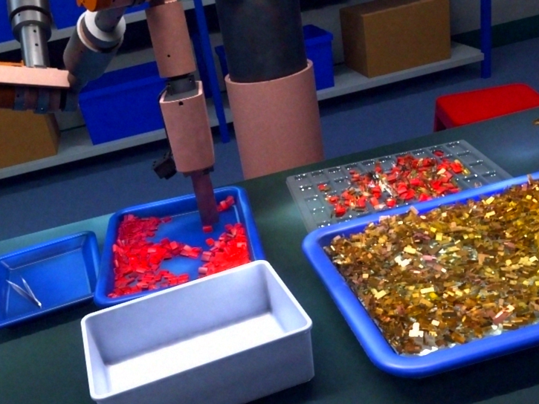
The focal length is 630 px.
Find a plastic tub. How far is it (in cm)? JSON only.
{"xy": [241, 315], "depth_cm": 64.1}
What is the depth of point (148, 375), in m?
0.595
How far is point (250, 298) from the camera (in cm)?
63.7
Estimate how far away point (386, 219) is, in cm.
67.9
